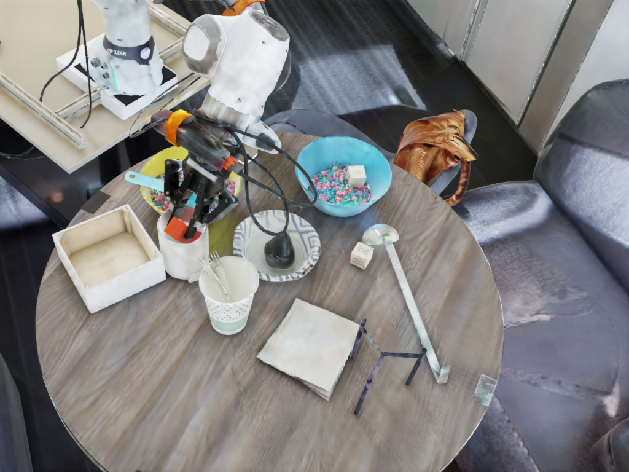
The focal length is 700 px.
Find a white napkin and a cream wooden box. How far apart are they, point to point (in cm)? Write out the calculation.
White napkin: at (311, 348), depth ≈ 108.5 cm
Cream wooden box: at (105, 278), depth ≈ 114.6 cm
Difference in the image plane ≈ 35.7 cm
Depth difference = 114.6 - 108.5 = 6.1 cm
Total distance = √(difference in the image plane² + depth difference²) = √(35.7² + 6.1²) = 36.2 cm
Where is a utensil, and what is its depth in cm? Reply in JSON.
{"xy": [144, 182], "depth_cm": 119.0}
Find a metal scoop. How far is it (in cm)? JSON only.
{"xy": [371, 235], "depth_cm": 119.9}
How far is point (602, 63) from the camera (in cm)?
247.7
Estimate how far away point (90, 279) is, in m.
1.141
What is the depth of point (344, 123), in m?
2.360
